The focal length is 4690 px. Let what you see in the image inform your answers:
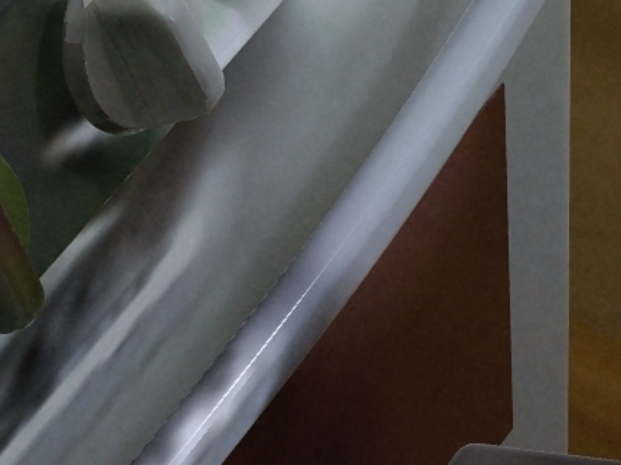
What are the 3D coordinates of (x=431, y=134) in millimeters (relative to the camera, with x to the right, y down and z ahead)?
(34, -28, 1325)

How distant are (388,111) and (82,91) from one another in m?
0.233

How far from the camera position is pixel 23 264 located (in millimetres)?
1201

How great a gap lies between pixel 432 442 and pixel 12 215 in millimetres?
412

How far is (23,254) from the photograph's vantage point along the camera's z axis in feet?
3.939

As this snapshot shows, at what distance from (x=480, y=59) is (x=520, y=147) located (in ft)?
0.738

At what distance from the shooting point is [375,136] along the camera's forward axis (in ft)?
4.764

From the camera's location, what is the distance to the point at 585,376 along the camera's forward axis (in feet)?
7.310

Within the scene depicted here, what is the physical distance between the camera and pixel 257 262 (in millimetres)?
1416

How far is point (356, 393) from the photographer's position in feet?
5.013

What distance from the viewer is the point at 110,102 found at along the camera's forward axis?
1241mm

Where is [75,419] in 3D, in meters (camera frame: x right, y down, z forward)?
(-0.068, 0.054, 1.353)

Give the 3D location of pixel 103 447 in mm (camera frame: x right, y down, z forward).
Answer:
(-61, 63, 1379)

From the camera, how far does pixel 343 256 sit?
1299 mm

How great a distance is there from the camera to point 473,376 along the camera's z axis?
1.615m

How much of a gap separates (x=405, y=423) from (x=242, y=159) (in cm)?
22.8
